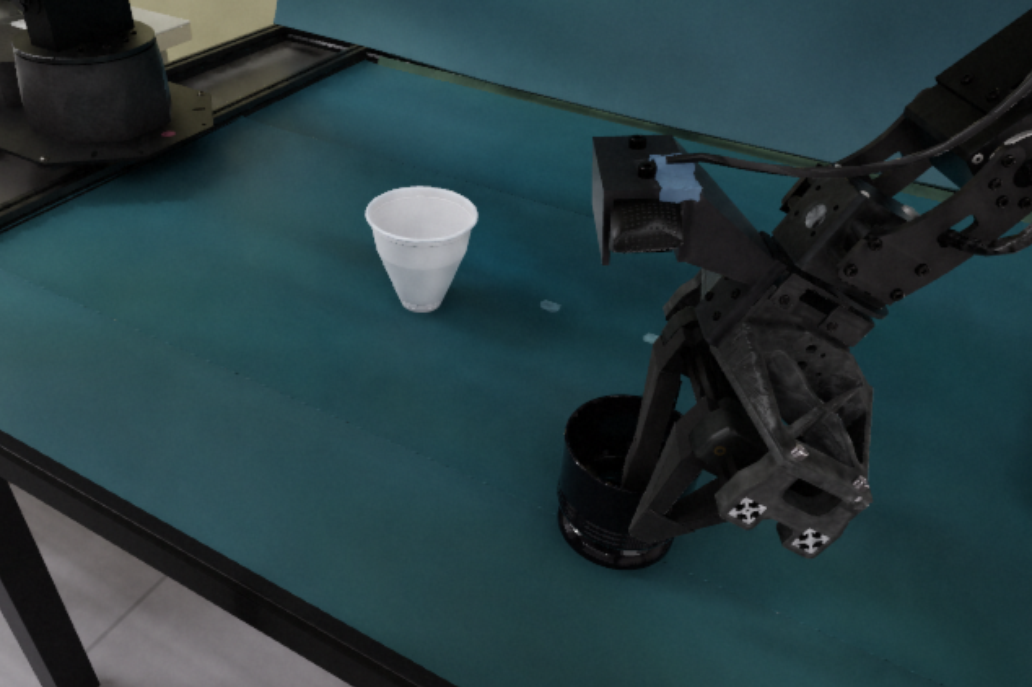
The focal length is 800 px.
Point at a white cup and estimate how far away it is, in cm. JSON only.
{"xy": [424, 254], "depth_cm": 56.1}
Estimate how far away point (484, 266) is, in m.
0.674
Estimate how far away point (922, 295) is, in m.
0.666
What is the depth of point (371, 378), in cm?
55.4
